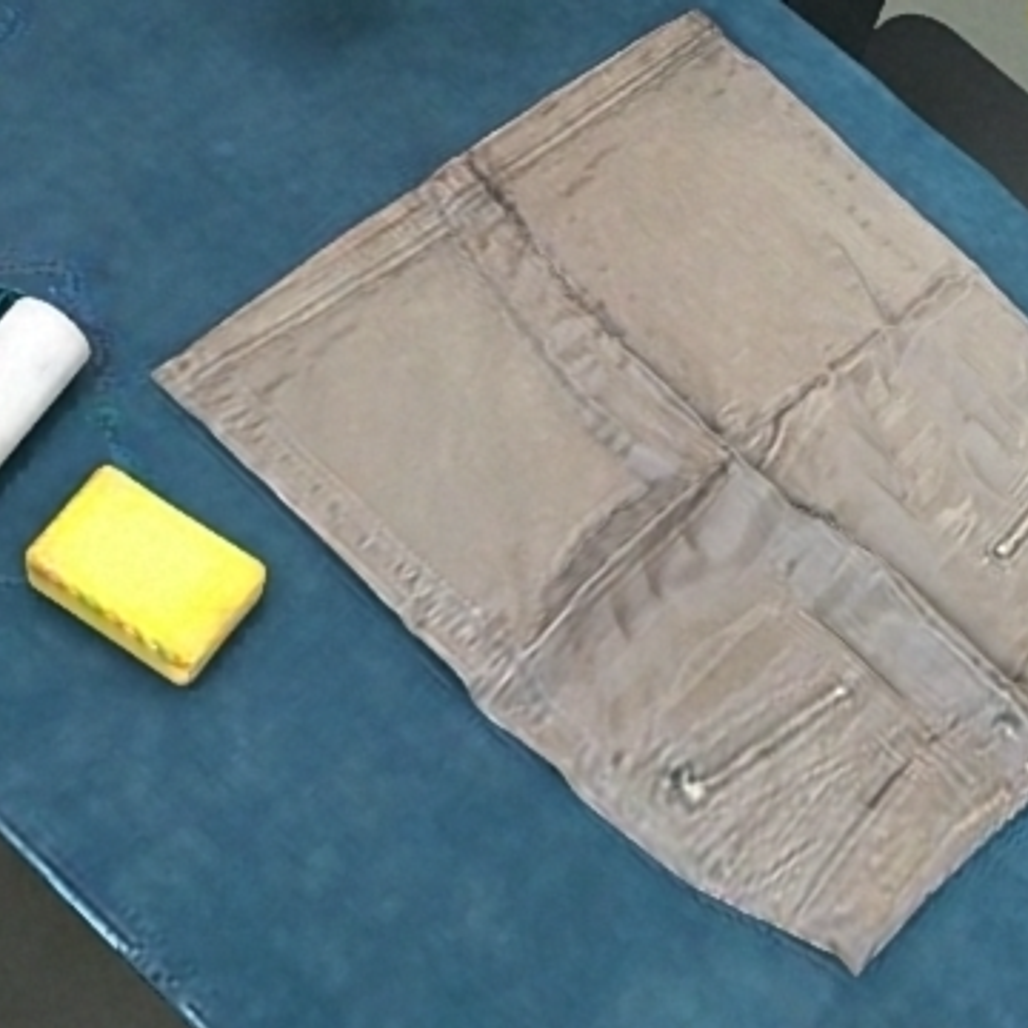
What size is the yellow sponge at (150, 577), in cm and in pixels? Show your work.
Physical size ≈ 10.4 cm
Edges: (58, 514), (230, 631)
Size in pixels = sqrt((230 - 58)^2 + (631 - 514)^2) = 208 px
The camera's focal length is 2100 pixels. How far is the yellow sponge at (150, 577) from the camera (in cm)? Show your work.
Depth = focal length * physical size / size in pixels = 2100 * 10.4 / 208 = 105.0 cm
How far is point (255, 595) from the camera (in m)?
1.072
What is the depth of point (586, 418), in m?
1.170
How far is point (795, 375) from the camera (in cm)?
120.5
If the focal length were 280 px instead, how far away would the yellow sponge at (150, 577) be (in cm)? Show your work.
Depth = focal length * physical size / size in pixels = 280 * 10.4 / 208 = 14.0 cm
